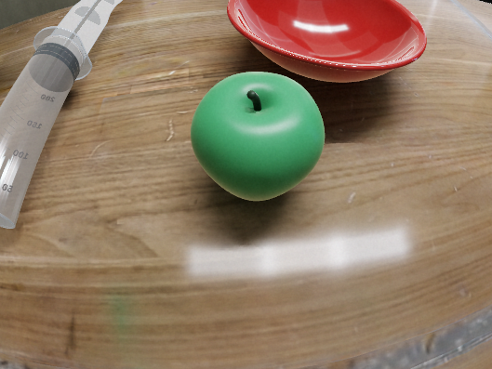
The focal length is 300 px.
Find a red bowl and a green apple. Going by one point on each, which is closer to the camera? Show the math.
Red bowl: pixel (267, 14), depth ≈ 26.0 cm
Green apple: pixel (266, 152), depth ≈ 12.6 cm
Comparison: 12.6 < 26.0
Closer to the camera: green apple
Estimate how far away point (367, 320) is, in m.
0.134
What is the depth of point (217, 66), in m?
0.260
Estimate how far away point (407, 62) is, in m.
0.174
